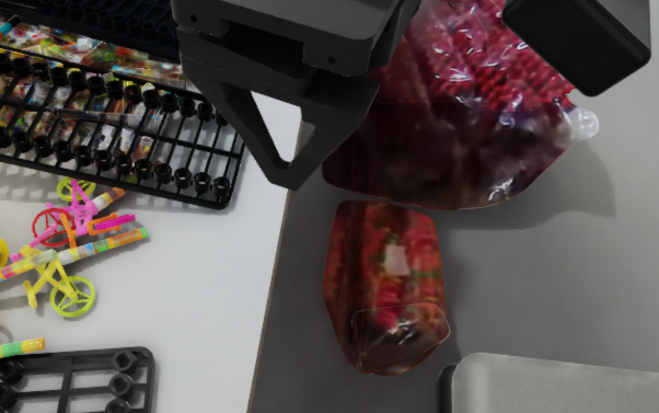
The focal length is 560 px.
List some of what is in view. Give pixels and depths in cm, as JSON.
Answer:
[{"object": "black grid tray", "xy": [1, 137], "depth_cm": 40.3}, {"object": "loose toy bicycle", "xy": [103, 202], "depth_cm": 41.3}]

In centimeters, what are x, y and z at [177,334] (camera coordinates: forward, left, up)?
(36.9, 10.0, -8.4)

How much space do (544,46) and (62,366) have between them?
12.94 inches

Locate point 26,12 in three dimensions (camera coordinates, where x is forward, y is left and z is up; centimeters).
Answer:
(50.0, 27.2, 17.4)

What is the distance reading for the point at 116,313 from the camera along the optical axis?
0.38m

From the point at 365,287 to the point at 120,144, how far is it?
570mm

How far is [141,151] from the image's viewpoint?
43.8 cm

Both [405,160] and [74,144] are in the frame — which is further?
[405,160]

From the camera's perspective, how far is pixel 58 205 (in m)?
0.42

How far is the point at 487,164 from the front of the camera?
1.01 meters

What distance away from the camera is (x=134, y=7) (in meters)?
0.51

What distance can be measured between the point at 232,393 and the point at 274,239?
4.46 inches

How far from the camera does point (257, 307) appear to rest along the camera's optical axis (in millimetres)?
382

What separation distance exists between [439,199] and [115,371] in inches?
30.35

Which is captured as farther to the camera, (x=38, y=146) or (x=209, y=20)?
(x=38, y=146)

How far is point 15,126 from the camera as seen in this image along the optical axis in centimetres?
43.6

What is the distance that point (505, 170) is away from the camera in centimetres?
101.1

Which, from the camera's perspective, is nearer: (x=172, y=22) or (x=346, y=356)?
(x=172, y=22)
